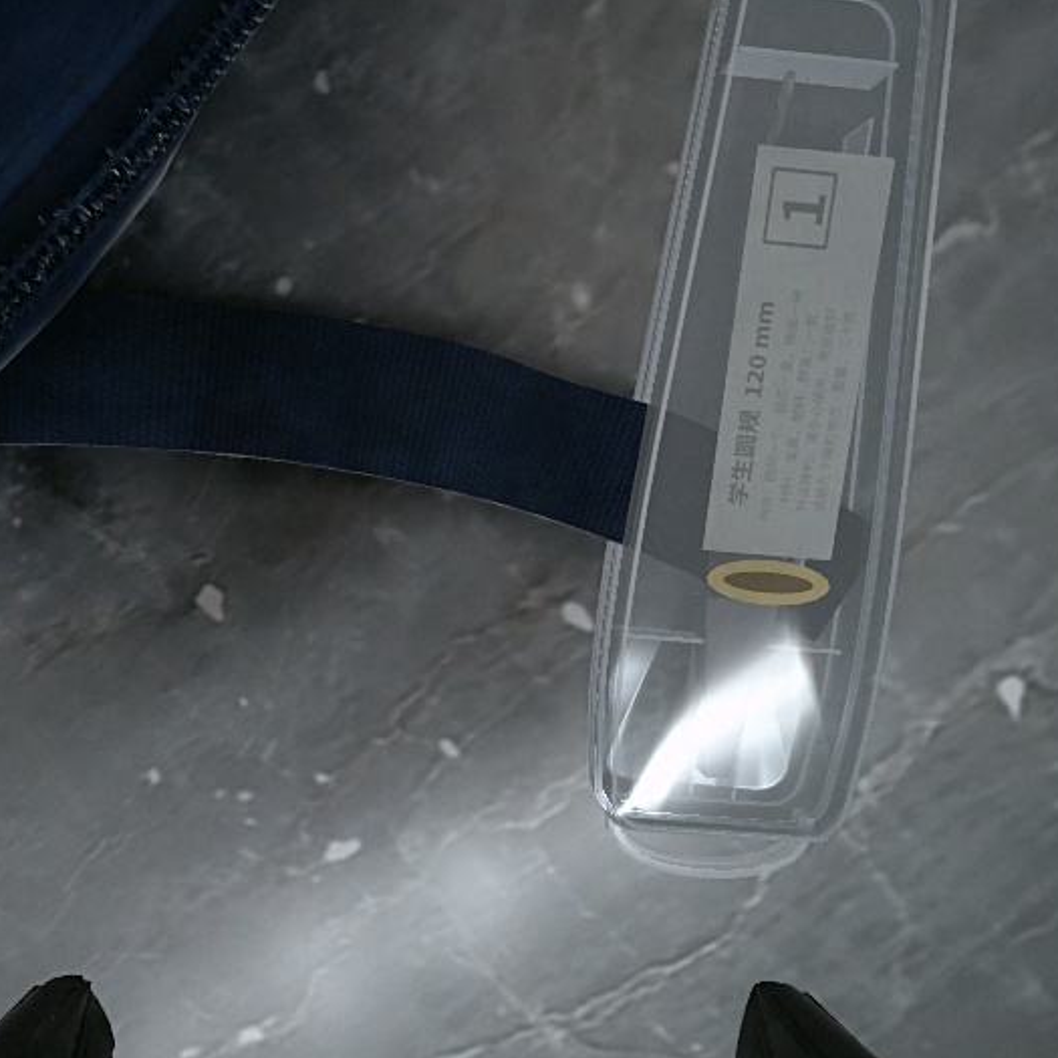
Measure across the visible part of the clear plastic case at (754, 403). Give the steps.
True span ≈ 4.1 cm
Endpoints: (636, 386), (914, 426)
Span in pixels = √((914 - 636)² + (426 - 386)²) = 281 px
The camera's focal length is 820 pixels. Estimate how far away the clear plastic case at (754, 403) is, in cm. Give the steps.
Distance from the camera = focal length · true span / span in pixels = 820 · 4.1 / 281 = 12.0 cm
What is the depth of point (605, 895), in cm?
15.0
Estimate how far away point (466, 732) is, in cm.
14.4
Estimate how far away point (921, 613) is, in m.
0.14
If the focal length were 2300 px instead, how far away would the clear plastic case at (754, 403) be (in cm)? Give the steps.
Distance from the camera = focal length · true span / span in pixels = 2300 · 4.1 / 281 = 33.6 cm
